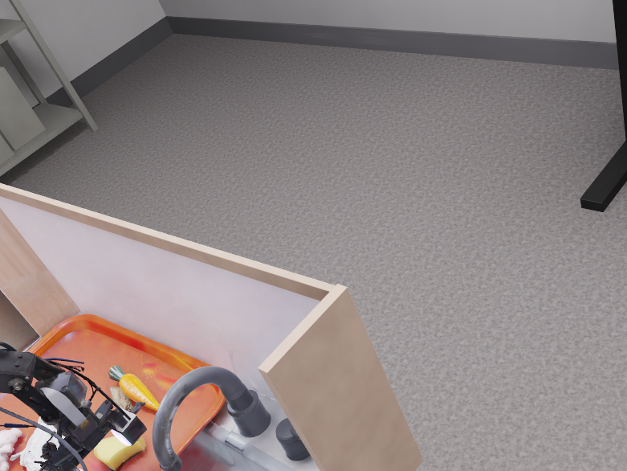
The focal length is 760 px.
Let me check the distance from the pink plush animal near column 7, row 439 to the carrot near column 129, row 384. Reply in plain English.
Straight line: 18.7cm.
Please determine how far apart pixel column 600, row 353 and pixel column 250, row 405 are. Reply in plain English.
approx 113.2cm
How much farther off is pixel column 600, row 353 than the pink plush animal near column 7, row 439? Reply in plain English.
About 68.9cm further away.
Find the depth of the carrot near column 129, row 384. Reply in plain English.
106.8cm, roughly.
